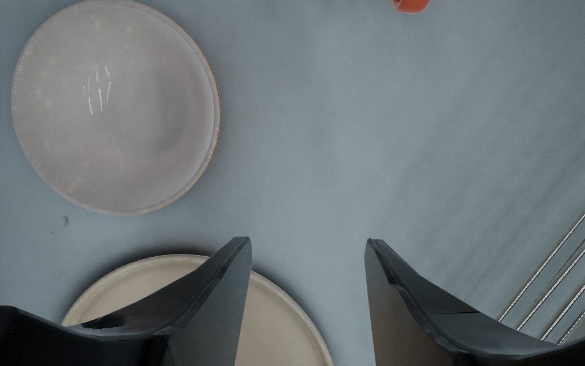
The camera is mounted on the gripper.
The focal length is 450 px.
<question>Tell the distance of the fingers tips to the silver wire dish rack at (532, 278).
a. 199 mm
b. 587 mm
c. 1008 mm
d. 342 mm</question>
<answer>a. 199 mm</answer>
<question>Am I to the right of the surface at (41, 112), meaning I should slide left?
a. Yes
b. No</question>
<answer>a. Yes</answer>
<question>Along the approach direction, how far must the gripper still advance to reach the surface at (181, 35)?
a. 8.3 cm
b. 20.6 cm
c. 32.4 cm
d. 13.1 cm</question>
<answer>d. 13.1 cm</answer>
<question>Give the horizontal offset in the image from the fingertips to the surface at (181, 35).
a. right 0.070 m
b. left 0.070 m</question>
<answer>b. left 0.070 m</answer>
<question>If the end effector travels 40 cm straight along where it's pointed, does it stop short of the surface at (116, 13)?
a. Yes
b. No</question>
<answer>b. No</answer>
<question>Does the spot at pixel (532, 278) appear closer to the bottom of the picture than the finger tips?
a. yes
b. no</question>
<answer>a. yes</answer>
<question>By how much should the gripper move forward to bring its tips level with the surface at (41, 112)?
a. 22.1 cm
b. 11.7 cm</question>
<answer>b. 11.7 cm</answer>
